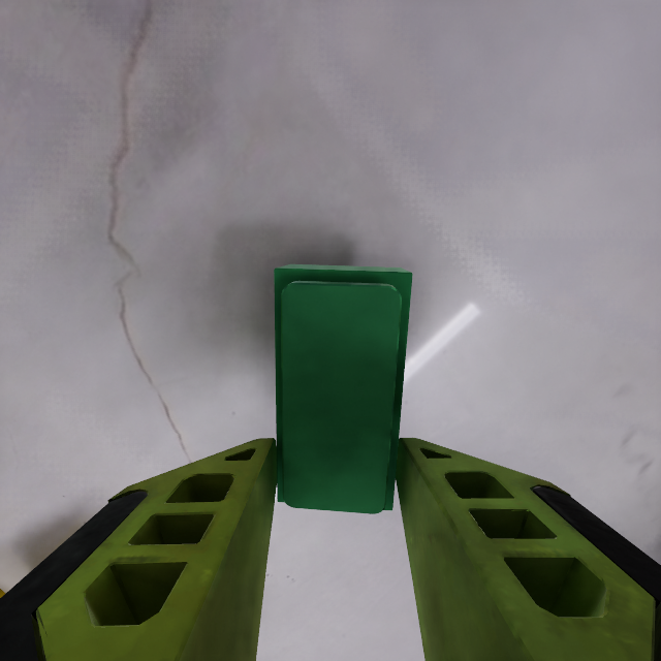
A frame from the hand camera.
Prompt: How far into the scene is the long green toy brick at pixel (351, 411), counting from the camera (inches)? No need to be exact. Say it as you would aloud.
Response: Three inches

Prompt: How far off is the point at (622, 31) from whoever took this picture (inches)? No need to be exact. Say it as you would aloud.
Response: Four inches

Prompt: please estimate depth for the point at (202, 303)
(Unit: inches) No need to be exact. Say it as you would aloud.
Response: Four inches

Prompt: does the point at (224, 447) sit further than 3 inches away from the lens
Yes or no?
Response: Yes

Prompt: Camera-to-point at (483, 225) range (inches)? No need to be exact. Say it as you would aloud.
Response: Four inches

Prompt: The point at (435, 254) or the point at (585, 491): which one is farther away from the camera?
Response: The point at (585, 491)

Prompt: How far apart, point to point, are the point at (585, 491) and the point at (483, 225) (inches)? No need to be exact. Say it as you would aloud.
Response: Five inches

